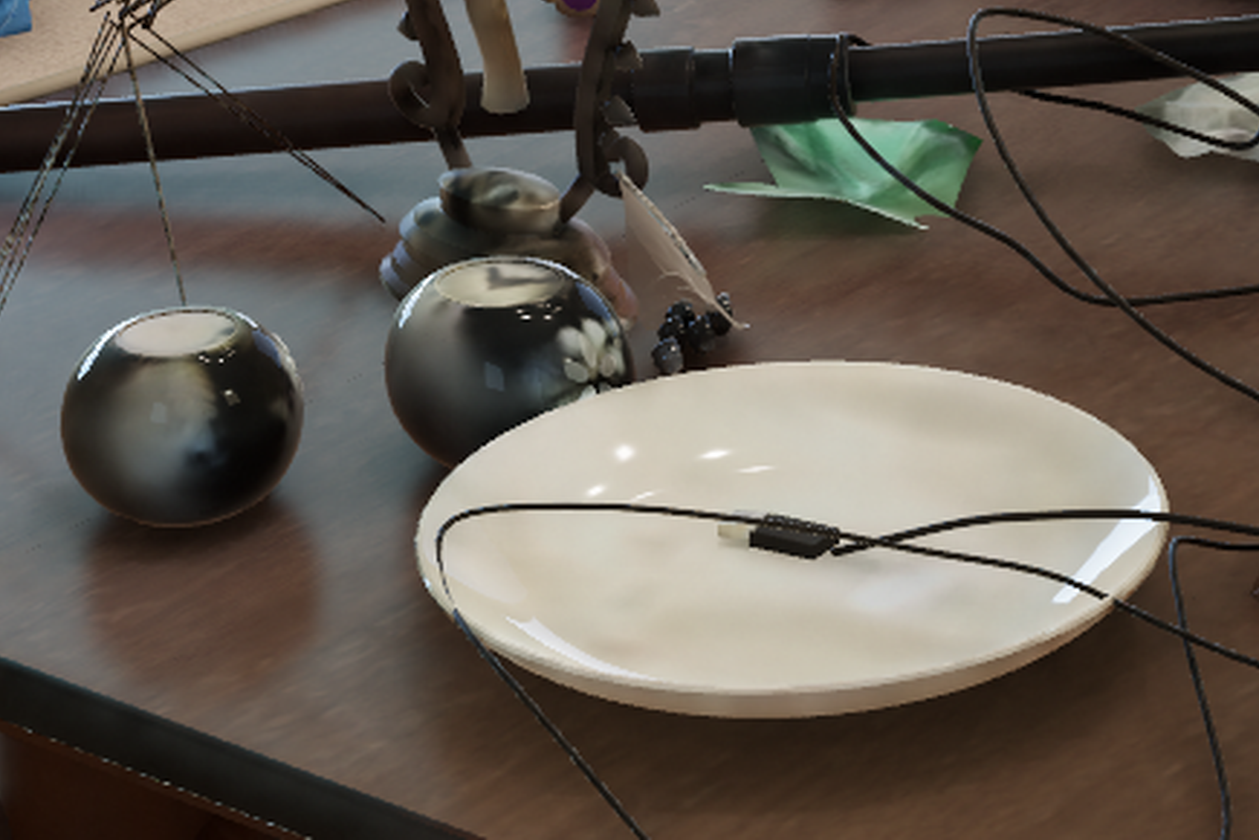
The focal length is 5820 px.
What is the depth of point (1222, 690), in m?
1.66
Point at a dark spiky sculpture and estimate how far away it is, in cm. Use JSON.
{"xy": [502, 201], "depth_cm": 193.5}
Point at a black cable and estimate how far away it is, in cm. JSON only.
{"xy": [1176, 296], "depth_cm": 189.4}
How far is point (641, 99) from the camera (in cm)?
202.0
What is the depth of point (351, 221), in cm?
203.5
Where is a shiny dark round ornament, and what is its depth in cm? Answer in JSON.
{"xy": [212, 380], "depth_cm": 179.3}
